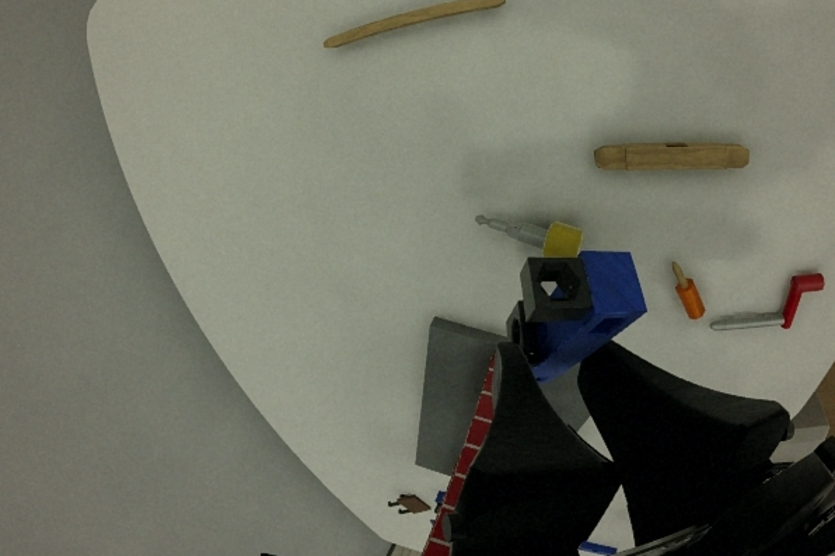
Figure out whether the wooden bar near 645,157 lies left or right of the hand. For the wooden bar near 645,157, it's right.
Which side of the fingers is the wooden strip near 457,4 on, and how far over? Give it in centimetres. 3.0 centimetres left, approximately.
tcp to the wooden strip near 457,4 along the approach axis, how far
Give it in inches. Approximately 1.5 inches.
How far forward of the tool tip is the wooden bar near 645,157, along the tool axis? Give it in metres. 0.024 metres along the approach axis.
